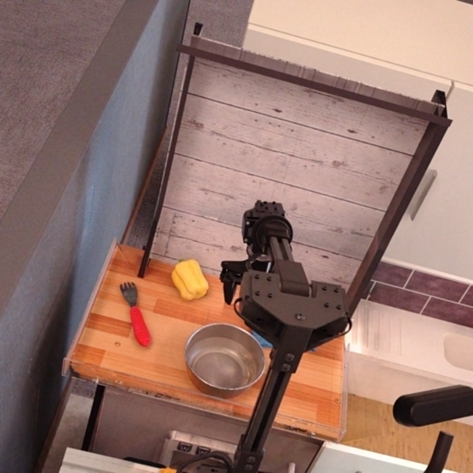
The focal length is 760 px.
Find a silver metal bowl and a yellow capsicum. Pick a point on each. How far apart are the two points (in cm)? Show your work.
Silver metal bowl: pixel (222, 351), depth ≈ 116.4 cm
Yellow capsicum: pixel (185, 272), depth ≈ 121.2 cm
Gap in the image plane ≈ 13.3 cm
Depth gap = 121.2 - 116.4 = 4.8 cm
Total distance = sqrt(gap in the image plane^2 + depth gap^2) = sqrt(13.3^2 + 4.8^2) = 14.1 cm
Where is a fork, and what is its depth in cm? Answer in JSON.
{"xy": [140, 336], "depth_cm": 113.7}
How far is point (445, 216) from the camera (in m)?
1.84
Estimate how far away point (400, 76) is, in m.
1.61
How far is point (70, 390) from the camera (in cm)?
168.3
